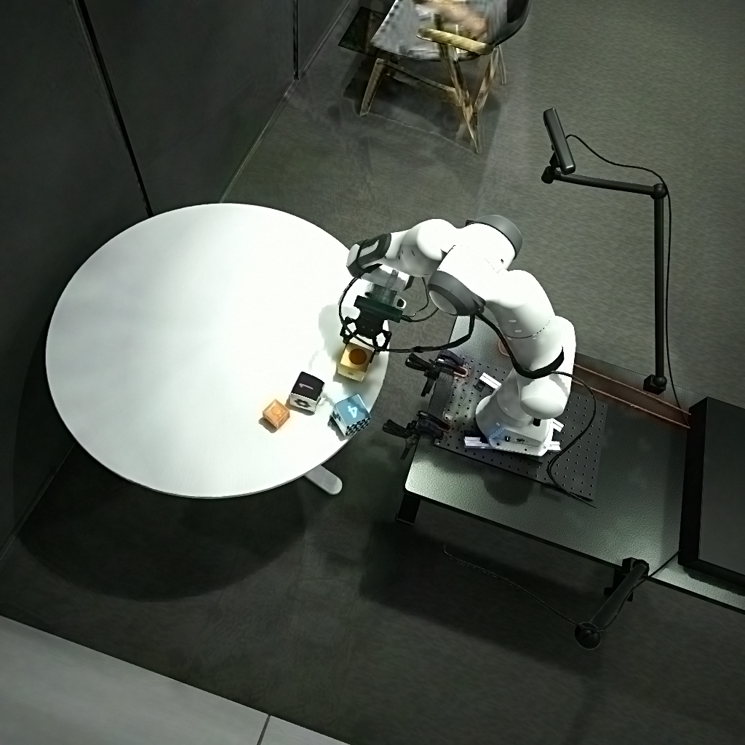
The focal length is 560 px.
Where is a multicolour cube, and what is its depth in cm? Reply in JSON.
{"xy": [354, 368], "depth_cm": 156.7}
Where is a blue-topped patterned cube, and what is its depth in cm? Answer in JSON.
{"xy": [343, 414], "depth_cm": 151.7}
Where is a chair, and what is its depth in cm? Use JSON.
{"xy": [423, 33], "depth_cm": 273.3}
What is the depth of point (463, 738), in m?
1.907
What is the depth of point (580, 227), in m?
3.034
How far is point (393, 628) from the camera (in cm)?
204.0
